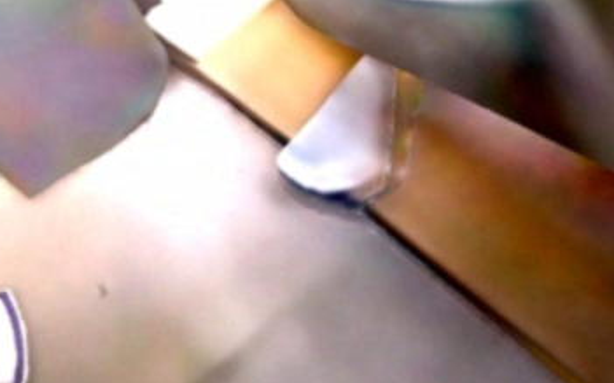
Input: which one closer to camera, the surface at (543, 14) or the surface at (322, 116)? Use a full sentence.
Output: Depth-wise, of the surface at (543, 14) and the surface at (322, 116), the nearer is the surface at (543, 14).
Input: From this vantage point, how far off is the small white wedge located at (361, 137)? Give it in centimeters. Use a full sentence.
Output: The camera's distance to the small white wedge located at (361, 137) comes out to 60.0 centimetres.
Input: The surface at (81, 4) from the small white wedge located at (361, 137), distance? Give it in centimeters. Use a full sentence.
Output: A string stretched from the surface at (81, 4) to the small white wedge located at (361, 137) would measure 40.4 centimetres.
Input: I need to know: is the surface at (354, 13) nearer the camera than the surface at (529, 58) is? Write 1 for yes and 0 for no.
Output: 0
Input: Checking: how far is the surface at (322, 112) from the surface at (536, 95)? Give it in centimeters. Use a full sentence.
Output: In the real scene, the surface at (322, 112) and the surface at (536, 95) are separated by 22.2 centimetres, point to point.
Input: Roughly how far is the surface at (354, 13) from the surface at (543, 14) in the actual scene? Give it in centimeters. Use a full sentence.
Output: The direct distance between the surface at (354, 13) and the surface at (543, 14) works out to 20.1 centimetres.
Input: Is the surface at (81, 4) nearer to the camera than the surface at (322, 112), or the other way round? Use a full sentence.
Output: In the comparison between the surface at (322, 112) and the surface at (81, 4), the closer to the camera is the surface at (322, 112).
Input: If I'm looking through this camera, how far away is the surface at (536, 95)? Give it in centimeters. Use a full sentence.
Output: The camera sees the surface at (536, 95) at a depth of 51.1 centimetres.
